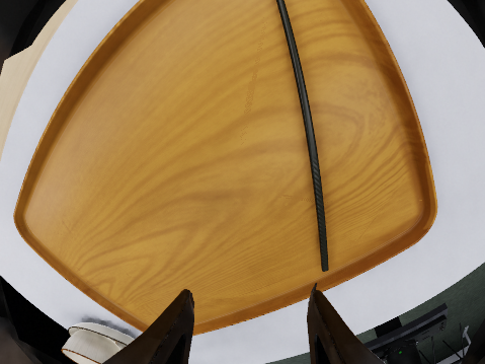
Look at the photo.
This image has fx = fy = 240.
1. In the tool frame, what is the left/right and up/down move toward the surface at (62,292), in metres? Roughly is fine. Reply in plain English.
Aligning the claw with the surface at (62,292) in the gripper frame takes 0.30m left and 0.16m down.
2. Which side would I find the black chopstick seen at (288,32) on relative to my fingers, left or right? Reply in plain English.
Relative to the gripper, the black chopstick seen at (288,32) is on the right.
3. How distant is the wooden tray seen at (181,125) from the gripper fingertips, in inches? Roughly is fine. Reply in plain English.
The wooden tray seen at (181,125) is located 4in from the end effector's fingertips.
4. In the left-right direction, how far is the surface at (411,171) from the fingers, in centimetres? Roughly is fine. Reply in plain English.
Relative to the jaws, the side-to-side position of the surface at (411,171) is 12cm right.
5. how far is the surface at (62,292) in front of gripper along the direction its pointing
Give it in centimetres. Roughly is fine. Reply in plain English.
To be level with the surface at (62,292), the gripper must still advance 8cm.
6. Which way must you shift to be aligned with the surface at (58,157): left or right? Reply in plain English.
In the photo, the surface at (58,157) is found to the left of the gripper.
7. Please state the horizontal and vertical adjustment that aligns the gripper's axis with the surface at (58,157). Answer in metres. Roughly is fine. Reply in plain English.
The sideways and vertical offset from the gripper's axis to the surface at (58,157) is 0.16m left and 0.05m up.
